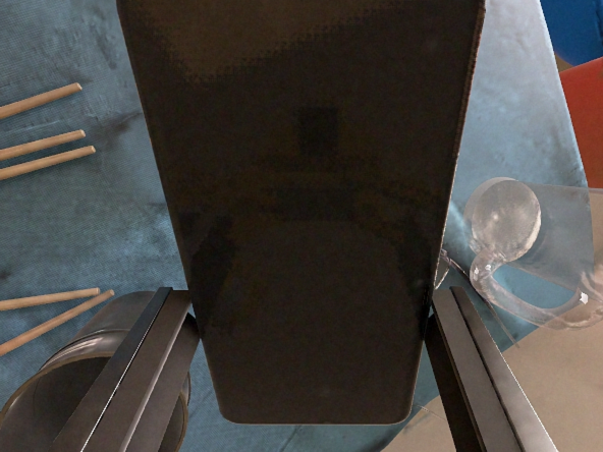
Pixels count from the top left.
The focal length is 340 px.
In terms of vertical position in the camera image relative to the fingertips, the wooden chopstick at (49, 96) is further up.
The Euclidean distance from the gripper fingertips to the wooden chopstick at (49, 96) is 22.0 cm.
